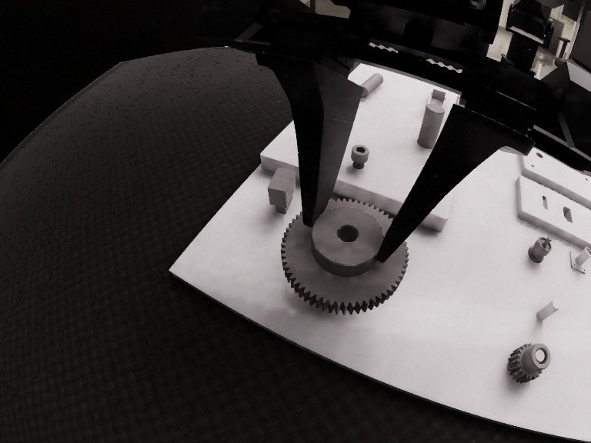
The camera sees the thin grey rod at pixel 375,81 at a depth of 31.7 centimetres.
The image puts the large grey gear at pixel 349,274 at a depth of 13.1 centimetres.
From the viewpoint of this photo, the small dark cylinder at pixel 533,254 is 17.2 centimetres away.
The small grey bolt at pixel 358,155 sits 20.6 centimetres from the camera.
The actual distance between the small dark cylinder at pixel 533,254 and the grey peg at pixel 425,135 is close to 12.9 centimetres.
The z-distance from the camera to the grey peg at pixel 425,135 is 22.5 centimetres.
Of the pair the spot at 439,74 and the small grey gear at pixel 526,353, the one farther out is the small grey gear at pixel 526,353.
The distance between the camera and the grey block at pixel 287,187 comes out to 19.1 centimetres.
